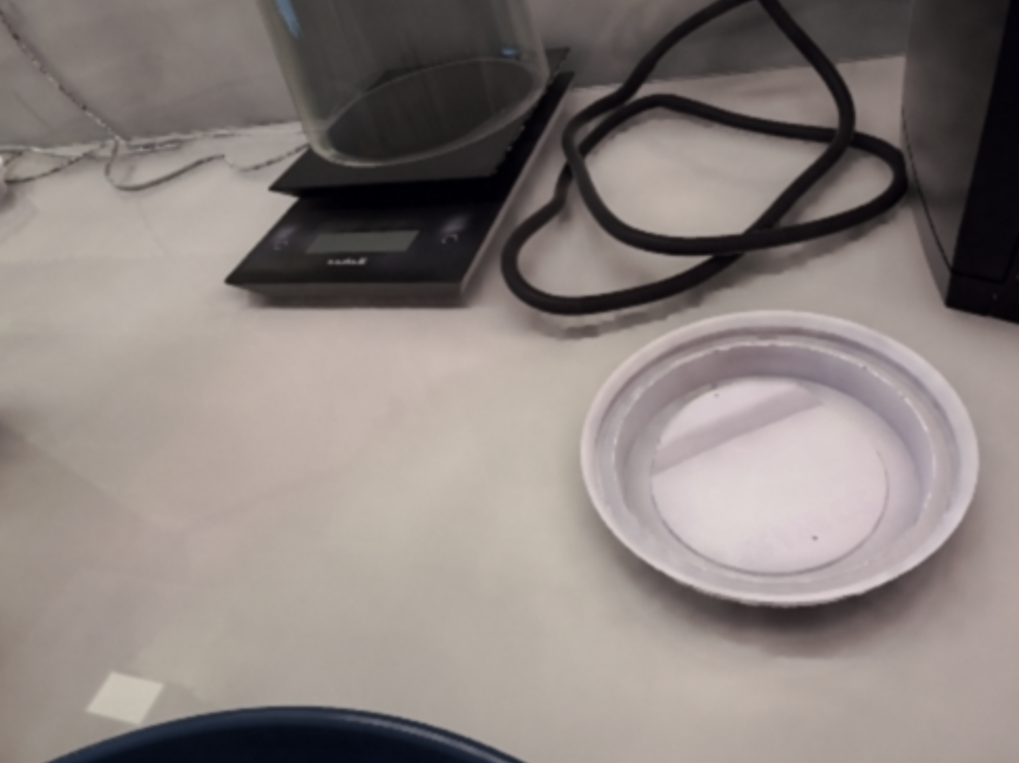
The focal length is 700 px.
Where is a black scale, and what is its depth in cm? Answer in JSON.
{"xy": [439, 244], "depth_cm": 28.1}
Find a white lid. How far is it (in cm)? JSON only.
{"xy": [843, 458], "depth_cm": 18.5}
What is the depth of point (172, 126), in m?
0.49
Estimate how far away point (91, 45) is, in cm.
46.2
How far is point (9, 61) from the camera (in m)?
0.49
